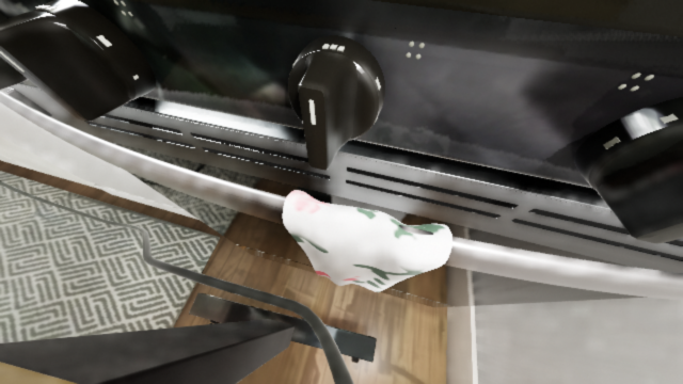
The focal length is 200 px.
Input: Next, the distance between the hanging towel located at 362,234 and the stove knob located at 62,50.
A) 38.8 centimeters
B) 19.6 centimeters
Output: B
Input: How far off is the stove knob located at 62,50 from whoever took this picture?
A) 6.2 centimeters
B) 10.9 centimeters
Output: B
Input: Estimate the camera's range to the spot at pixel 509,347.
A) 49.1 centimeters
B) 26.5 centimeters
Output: A
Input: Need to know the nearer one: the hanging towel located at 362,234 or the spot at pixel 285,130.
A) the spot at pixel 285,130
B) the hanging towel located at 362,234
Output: B
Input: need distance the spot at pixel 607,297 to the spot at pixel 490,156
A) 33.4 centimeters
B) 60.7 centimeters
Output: A
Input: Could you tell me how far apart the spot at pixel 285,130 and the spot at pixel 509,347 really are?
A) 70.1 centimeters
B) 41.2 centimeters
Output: A
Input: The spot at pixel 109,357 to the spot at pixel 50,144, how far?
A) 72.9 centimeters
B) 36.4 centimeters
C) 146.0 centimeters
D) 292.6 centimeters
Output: A
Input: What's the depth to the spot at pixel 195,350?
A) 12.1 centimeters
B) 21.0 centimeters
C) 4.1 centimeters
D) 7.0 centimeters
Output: B
